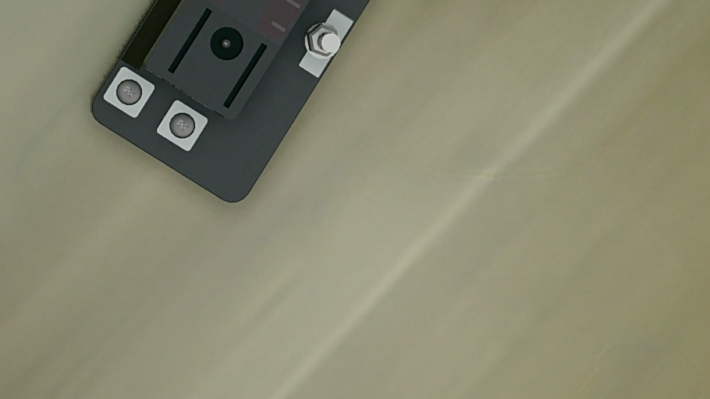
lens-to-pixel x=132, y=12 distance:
98.7cm
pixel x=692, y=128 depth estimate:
101.4cm
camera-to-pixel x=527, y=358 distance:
101.2cm
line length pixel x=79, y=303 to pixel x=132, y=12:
7.8cm
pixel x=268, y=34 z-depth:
97.4cm
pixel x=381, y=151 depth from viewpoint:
100.1cm
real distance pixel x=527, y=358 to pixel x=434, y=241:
4.1cm
